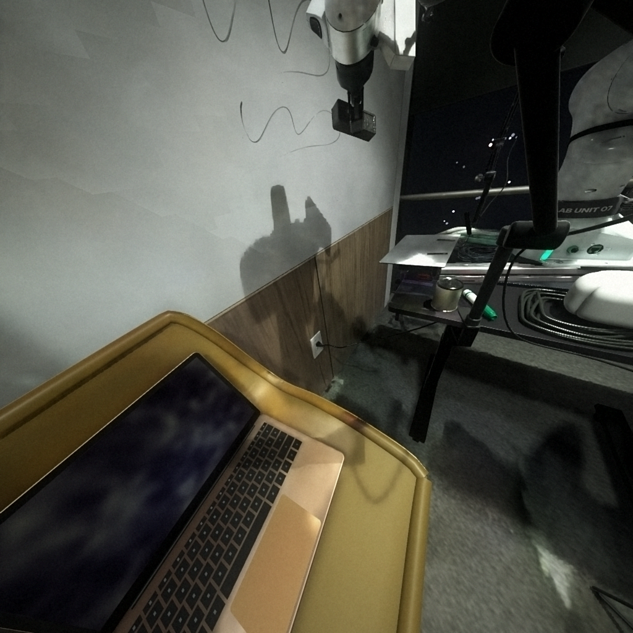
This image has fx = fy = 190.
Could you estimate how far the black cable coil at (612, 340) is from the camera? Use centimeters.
33.7 cm
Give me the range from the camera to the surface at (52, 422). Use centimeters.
25.3 cm
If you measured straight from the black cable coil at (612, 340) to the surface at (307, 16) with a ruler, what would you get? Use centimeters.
79.6 cm
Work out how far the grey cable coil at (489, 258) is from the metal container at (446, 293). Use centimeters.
31.9 cm
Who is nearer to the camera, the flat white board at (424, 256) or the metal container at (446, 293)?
The metal container
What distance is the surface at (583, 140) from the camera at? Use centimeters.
40.0 cm
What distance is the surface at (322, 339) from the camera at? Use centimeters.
104.3 cm
